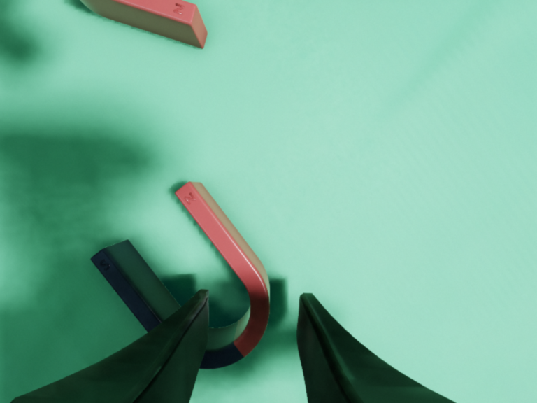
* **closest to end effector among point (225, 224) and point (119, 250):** Point (225, 224)
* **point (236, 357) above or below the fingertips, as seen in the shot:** Below
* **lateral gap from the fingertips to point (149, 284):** Left: 5.3 cm
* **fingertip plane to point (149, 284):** 1.5 cm
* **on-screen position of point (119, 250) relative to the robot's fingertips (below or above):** Above
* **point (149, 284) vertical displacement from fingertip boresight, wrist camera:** Up: 0.5 cm
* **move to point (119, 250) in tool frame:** Left: 6.6 cm, then up: 2.3 cm, then forward: 1.6 cm
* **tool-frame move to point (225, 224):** Left: 1.4 cm, then up: 3.6 cm, then forward: 1.5 cm
